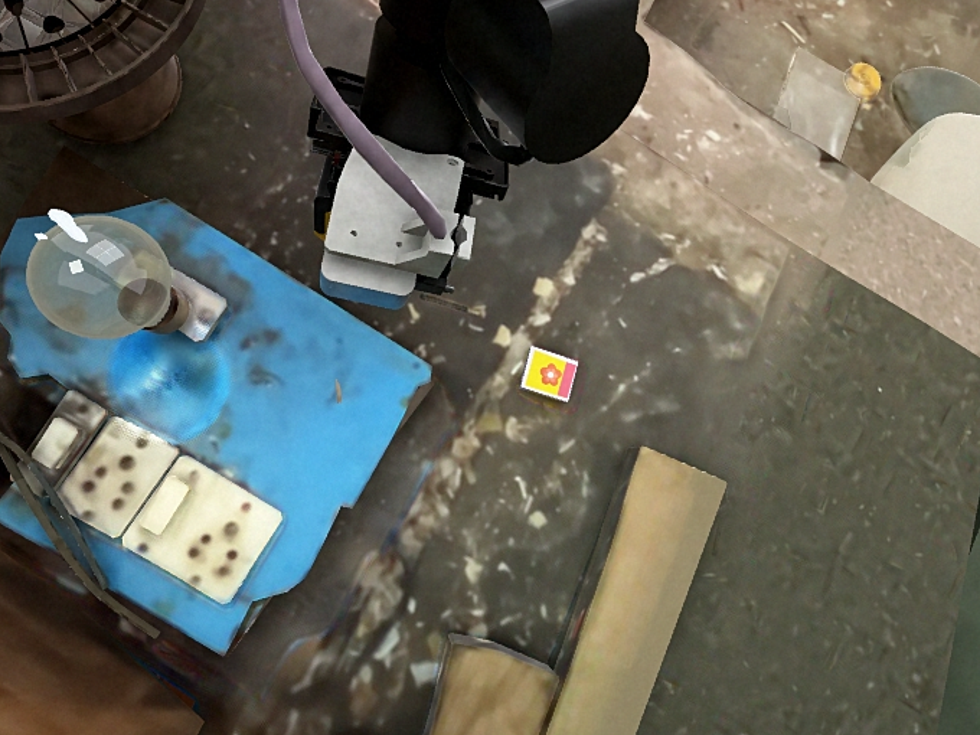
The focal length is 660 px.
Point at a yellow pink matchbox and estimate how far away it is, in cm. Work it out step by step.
Pixel: (552, 384)
Endpoints: (524, 367), (572, 382)
Size in pixels = √((572 - 524)² + (382 - 367)²) = 50 px
Physical size ≈ 3.4 cm
Distance from the camera = focal length · physical size / size in pixels = 660 · 3.4 / 50 = 44.9 cm
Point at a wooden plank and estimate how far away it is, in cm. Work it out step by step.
Pixel: (623, 597)
Endpoints: (577, 597), (674, 629)
Size in pixels = √((674 - 577)² + (629 - 597)²) = 102 px
Physical size ≈ 6.2 cm
Distance from the camera = focal length · physical size / size in pixels = 660 · 6.2 / 102 = 40.1 cm
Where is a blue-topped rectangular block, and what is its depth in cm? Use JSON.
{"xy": [212, 350], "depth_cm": 37.1}
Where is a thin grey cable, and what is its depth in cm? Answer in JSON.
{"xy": [9, 459], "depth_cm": 32.3}
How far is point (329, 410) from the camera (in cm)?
37.7
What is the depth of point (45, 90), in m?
0.303
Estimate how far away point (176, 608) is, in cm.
35.2
